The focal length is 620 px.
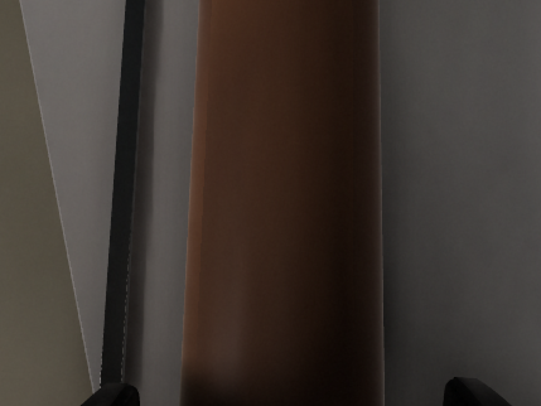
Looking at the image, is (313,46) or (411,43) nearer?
(313,46)

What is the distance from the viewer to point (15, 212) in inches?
6.87

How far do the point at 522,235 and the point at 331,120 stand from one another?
0.065m

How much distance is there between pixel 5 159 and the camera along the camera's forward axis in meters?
0.178

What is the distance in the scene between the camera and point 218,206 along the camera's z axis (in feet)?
0.385

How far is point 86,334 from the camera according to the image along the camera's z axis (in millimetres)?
151

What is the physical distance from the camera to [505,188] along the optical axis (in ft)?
0.500

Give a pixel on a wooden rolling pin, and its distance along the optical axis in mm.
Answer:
(262, 53), 119 mm

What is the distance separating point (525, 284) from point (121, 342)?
9.7cm

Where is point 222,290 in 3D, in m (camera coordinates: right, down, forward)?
(-0.008, 0.016, 0.113)

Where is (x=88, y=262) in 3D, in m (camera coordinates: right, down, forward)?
(-0.043, 0.014, 0.155)

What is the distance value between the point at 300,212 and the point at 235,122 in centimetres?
2.2

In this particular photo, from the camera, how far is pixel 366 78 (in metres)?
0.125

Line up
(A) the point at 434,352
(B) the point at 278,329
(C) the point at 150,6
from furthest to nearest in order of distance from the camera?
(C) the point at 150,6 → (A) the point at 434,352 → (B) the point at 278,329

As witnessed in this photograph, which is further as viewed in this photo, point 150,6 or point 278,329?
point 150,6

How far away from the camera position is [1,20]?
187 mm

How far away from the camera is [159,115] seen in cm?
16.1

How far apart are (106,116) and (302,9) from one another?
0.065 metres
